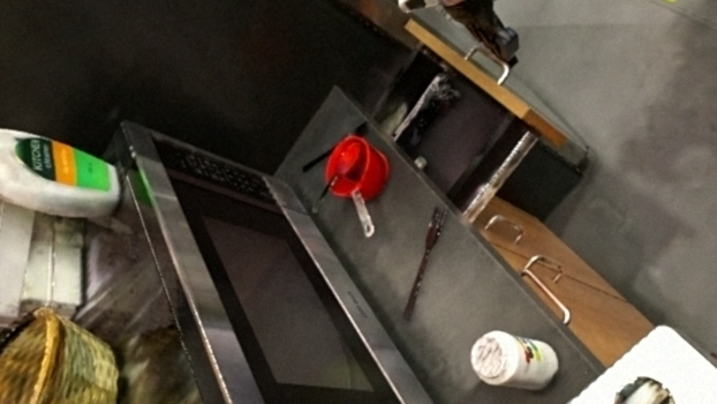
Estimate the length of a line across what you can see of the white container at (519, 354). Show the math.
True span ~ 5.2 cm
Opposite edges: (508, 386), (520, 337)
Span in the image = sqrt((520 - 508)**2 + (386 - 337)**2) = 50 px
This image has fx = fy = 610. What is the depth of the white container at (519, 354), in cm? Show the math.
Distance from the camera = focal length * true span / span in the image = 610 * 5.2 / 50 = 63.4 cm
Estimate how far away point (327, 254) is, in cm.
89.7
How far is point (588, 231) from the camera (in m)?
1.618
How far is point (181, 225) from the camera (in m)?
0.697
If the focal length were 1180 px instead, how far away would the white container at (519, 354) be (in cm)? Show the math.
Distance from the camera = focal length * true span / span in the image = 1180 * 5.2 / 50 = 122.7 cm
